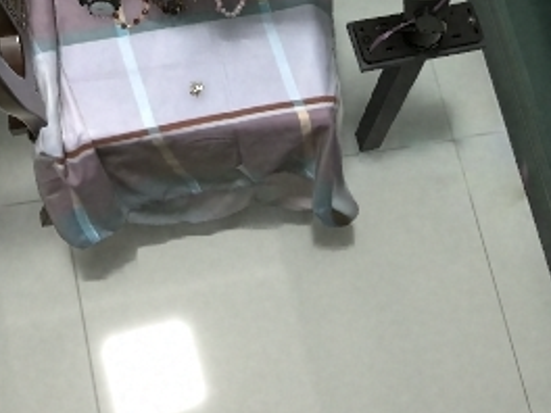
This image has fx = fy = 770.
Query: Check whether point (78, 186) lies at a greater depth than point (124, 245). (yes/no)
Result: No
Query: Guess how far point (499, 99) is from the lens. Answer in cm.
Result: 167
Query: How far is point (320, 353) from me, looking through this camera? Answer in cm.
Result: 147
Query: Now find how far point (476, 55) is from point (499, 178). Answer in cm.
Result: 29
